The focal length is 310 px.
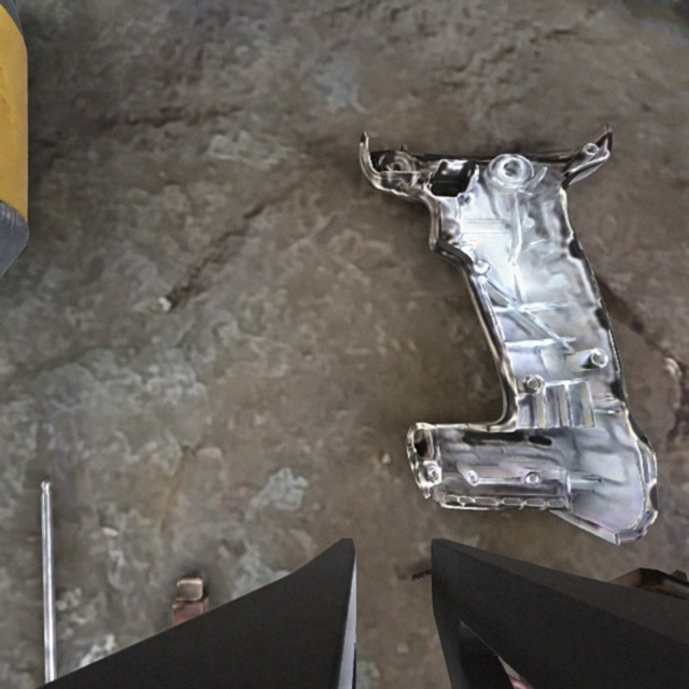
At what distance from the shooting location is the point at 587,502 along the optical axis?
117 mm

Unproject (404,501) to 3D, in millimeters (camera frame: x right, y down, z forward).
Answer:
(25, 64, 128)

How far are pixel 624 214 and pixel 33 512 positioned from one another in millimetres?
285

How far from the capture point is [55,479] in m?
0.130

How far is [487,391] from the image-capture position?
132 mm

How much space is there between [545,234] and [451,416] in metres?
0.081

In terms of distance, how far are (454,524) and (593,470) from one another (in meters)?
0.056

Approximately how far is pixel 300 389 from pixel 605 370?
0.372 feet

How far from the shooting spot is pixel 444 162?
122 mm

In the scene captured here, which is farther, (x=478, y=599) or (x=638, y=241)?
(x=638, y=241)

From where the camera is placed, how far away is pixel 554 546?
4.96 inches

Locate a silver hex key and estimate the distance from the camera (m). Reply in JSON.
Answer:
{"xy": [50, 580], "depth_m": 0.123}

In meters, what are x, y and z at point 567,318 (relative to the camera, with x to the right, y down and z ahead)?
(0.085, -0.010, 0.119)

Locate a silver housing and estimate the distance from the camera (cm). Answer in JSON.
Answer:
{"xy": [603, 490], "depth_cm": 11.3}

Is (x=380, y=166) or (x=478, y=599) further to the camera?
(x=380, y=166)

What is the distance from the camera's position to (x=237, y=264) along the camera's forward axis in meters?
0.139

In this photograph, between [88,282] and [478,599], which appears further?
[88,282]

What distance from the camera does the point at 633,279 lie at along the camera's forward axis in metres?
0.137

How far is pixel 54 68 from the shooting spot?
5.85 inches
